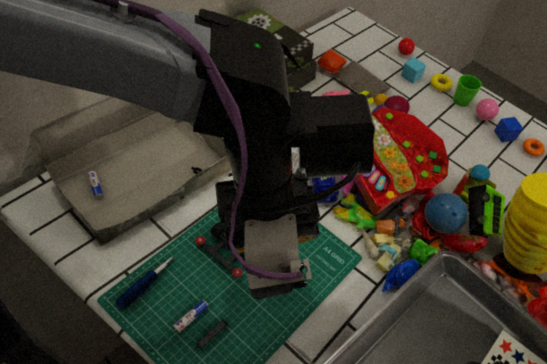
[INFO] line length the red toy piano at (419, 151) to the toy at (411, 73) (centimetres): 27.1
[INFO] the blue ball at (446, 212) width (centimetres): 6.2
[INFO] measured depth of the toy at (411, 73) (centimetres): 89.8
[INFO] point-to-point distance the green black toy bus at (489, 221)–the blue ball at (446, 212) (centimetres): 7.6
